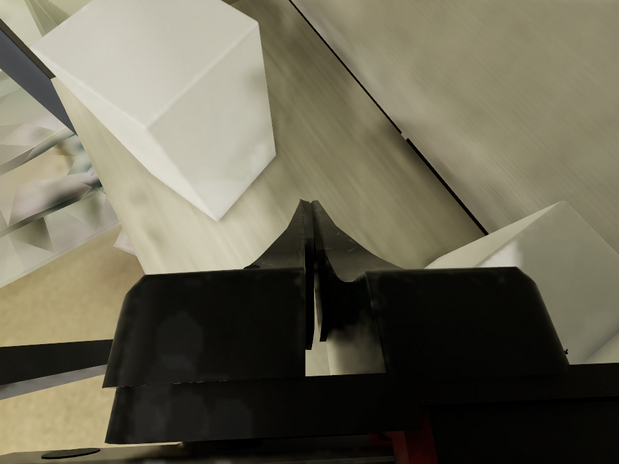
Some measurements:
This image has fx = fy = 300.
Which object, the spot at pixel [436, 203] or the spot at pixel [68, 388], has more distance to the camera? the spot at pixel [68, 388]
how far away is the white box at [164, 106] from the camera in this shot roughly 15.8 centimetres
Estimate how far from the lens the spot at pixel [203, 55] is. roughly 16.9 centimetres
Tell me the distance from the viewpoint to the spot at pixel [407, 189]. roughly 31.3 centimetres
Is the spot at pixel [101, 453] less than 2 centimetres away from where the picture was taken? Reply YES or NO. NO
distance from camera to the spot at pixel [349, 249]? roughly 8.9 centimetres
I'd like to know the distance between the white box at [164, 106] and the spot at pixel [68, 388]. roughly 187.8 centimetres
